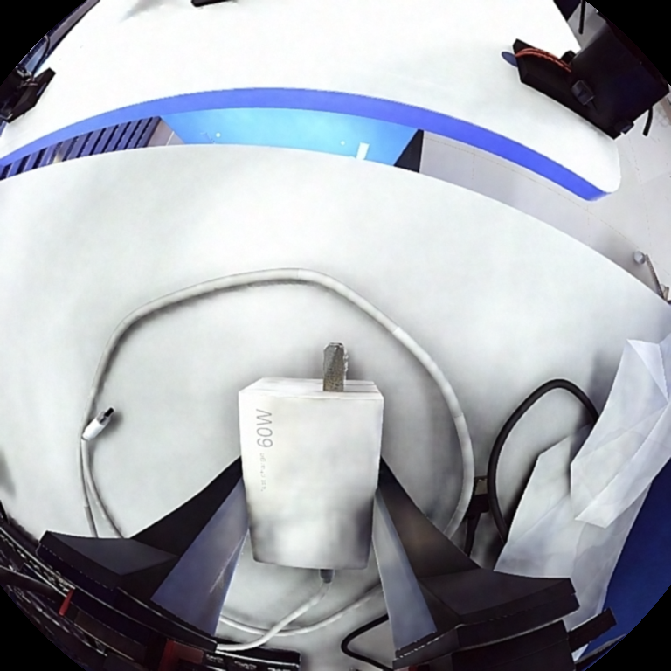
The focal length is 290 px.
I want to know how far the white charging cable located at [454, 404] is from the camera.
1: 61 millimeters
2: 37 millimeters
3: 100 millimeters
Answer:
3
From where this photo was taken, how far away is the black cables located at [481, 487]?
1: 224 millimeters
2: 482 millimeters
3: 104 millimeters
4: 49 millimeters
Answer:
3
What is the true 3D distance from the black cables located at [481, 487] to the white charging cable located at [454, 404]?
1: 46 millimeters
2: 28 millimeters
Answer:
1
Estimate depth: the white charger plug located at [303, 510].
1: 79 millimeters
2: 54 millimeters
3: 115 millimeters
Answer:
1
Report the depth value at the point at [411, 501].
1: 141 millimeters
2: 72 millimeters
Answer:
2
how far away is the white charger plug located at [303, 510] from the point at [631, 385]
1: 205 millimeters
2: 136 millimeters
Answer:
2
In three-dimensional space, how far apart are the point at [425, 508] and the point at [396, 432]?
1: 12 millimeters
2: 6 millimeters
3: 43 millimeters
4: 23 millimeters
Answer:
3
